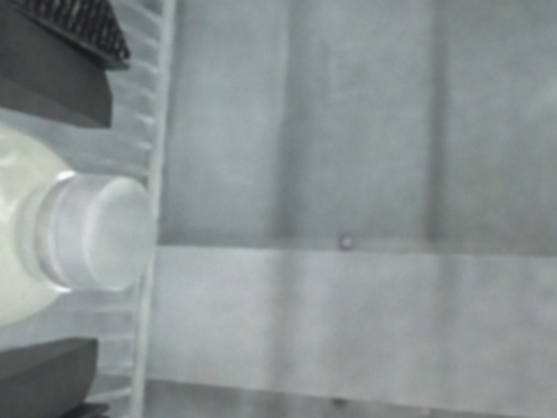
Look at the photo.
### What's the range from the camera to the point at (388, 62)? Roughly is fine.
43 cm.

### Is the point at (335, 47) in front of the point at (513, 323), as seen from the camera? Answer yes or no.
No.

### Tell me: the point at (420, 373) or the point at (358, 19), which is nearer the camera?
The point at (420, 373).

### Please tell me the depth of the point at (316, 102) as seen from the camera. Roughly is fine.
45 cm.

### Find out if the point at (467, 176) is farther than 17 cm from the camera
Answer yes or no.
Yes.

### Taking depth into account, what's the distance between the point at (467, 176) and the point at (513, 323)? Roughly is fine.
9 cm.

